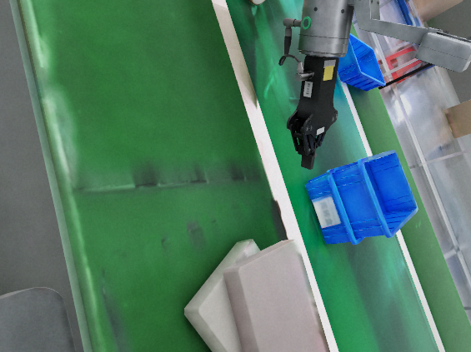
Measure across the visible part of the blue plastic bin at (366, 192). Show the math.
Physical size ≈ 13.5 cm
Opposite edges: (363, 158), (391, 237)
Size in the image = √((391 − 363)² + (237 − 158)²) = 84 px
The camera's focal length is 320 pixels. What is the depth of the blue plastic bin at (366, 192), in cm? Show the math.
Distance = focal length × physical size ÷ size in the image = 320 × 13.5 ÷ 84 = 51.4 cm
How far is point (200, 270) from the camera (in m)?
0.382
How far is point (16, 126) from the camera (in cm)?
94.6
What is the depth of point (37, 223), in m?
0.908
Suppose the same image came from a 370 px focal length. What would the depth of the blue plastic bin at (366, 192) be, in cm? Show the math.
Distance = focal length × physical size ÷ size in the image = 370 × 13.5 ÷ 84 = 59.5 cm
